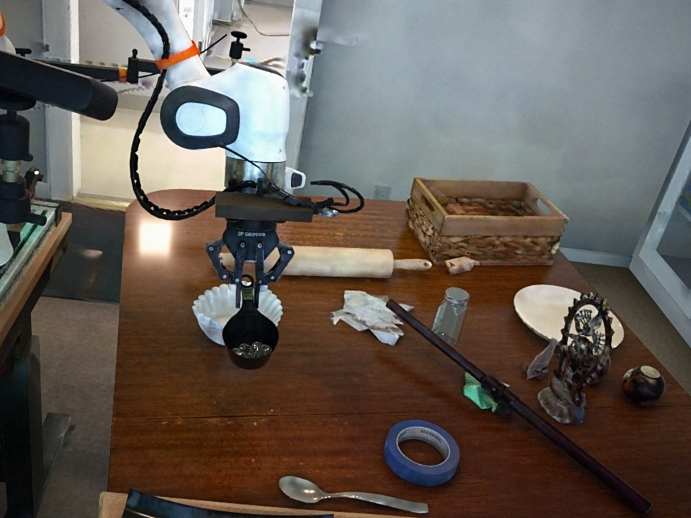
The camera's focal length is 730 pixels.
From where this photo was taken, how far away is the dark long rod located at (511,400)? Use a full sentence.
Answer: From where the picture was taken, the dark long rod located at (511,400) is about 117 cm away.
How far back from the lens is the woven basket located at (531,232)? Use a full sentence.
Answer: Looking through the camera, the woven basket located at (531,232) is about 162 cm away.
Assess if the dark round jar located at (638,388) is at a larger distance from the camera than the spot at (559,272). (Y/N)
Answer: N
Pick the nearer of the black measuring cup located at (250,333) and the spot at (472,279). Use a full sentence.
Answer: Out of the black measuring cup located at (250,333) and the spot at (472,279), closest to the camera is the black measuring cup located at (250,333).
Need to know the nearer one: the dark metal statue located at (558,398) or the wooden rolling pin located at (381,259). Use a full sentence.
Answer: Depth-wise, of the dark metal statue located at (558,398) and the wooden rolling pin located at (381,259), the nearer is the dark metal statue.
